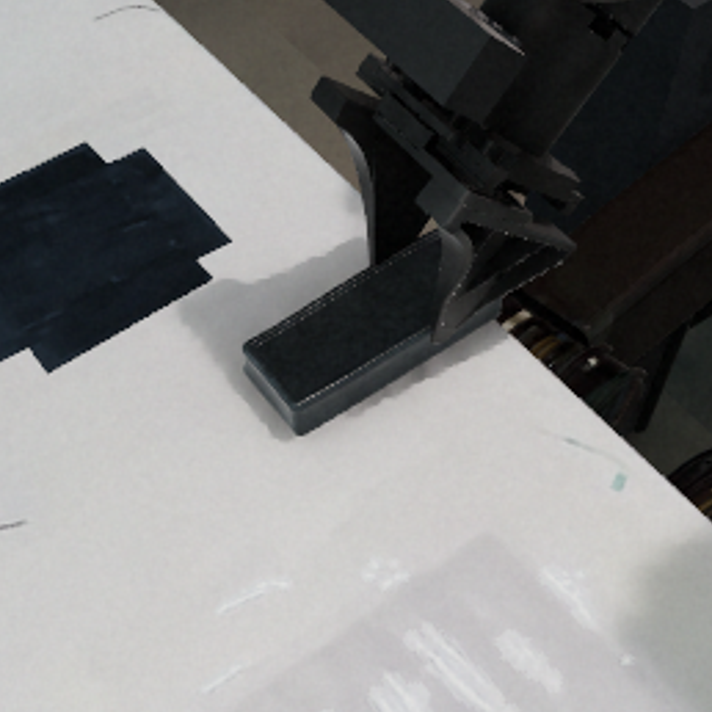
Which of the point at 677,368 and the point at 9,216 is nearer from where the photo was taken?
the point at 9,216

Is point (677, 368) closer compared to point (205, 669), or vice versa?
point (205, 669)

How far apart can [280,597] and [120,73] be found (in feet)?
1.259

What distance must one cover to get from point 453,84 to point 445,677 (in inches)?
9.00

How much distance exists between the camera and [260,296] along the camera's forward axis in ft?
1.694

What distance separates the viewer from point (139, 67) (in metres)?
0.639

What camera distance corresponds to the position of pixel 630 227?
813 millimetres

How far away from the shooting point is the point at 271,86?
183.2 centimetres

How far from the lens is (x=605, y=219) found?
32.31 inches

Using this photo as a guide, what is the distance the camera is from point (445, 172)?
369mm

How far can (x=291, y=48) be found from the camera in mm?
1899

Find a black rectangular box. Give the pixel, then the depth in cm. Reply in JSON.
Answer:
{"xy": [382, 324], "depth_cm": 47.0}

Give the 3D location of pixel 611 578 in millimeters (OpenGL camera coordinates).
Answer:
(109, -96, -412)

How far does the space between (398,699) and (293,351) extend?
16.9cm

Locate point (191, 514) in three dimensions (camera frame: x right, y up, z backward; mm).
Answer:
(-76, -74, -437)

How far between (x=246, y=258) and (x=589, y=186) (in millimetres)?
520

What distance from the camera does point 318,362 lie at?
17.98 inches
